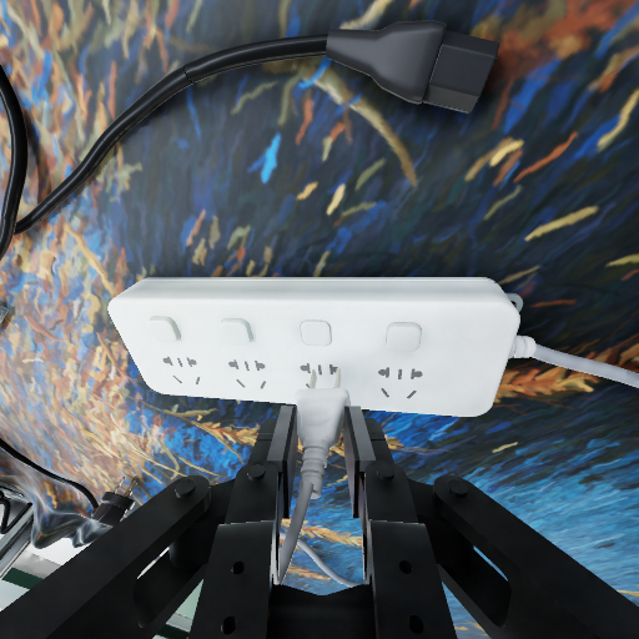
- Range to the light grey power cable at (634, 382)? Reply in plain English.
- It's roughly 6.0 inches from the lens.
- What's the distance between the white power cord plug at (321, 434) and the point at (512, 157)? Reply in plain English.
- About 5.2 inches.
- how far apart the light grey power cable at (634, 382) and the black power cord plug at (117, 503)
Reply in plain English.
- 16.9 inches
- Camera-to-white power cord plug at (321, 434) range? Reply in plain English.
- The camera is 4.7 inches from the white power cord plug at (321, 434).
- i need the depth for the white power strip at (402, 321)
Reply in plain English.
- 5.5 inches, roughly.
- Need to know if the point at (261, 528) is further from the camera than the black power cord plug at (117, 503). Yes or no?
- No.
